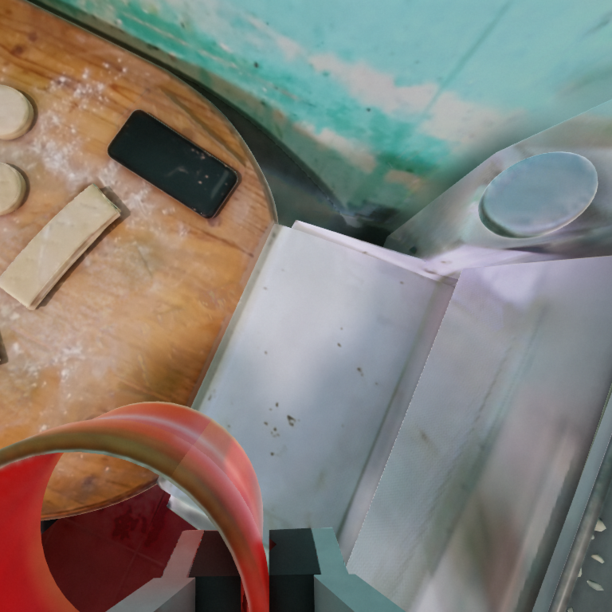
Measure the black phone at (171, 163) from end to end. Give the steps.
Real span ≈ 16.5 cm
Edges: (119, 129), (225, 199)
Apparent span = sqrt((225 - 119)^2 + (199 - 129)^2) = 127 px
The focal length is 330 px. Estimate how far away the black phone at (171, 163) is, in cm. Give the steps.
Depth = focal length * real span / apparent span = 330 * 16.5 / 127 = 42.9 cm
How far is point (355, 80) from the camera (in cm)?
36.2
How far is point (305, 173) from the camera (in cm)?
59.2
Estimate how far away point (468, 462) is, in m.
0.236
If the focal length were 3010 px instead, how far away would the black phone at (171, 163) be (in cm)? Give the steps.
Depth = focal length * real span / apparent span = 3010 * 16.5 / 127 = 391.1 cm
